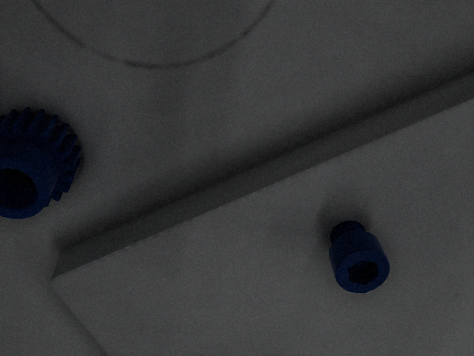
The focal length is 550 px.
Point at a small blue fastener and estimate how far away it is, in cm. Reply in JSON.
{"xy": [363, 251], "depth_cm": 12.4}
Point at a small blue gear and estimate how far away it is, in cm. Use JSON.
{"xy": [50, 161], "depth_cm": 12.6}
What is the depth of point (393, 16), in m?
0.13
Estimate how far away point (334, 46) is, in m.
0.13
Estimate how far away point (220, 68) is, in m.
0.13
